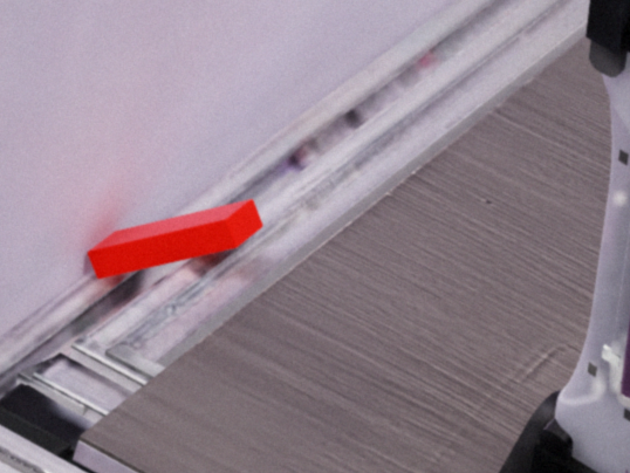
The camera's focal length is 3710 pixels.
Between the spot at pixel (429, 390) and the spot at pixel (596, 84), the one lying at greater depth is the spot at pixel (596, 84).
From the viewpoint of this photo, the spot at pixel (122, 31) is 154 centimeters away.
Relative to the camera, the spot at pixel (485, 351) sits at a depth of 156 centimeters.
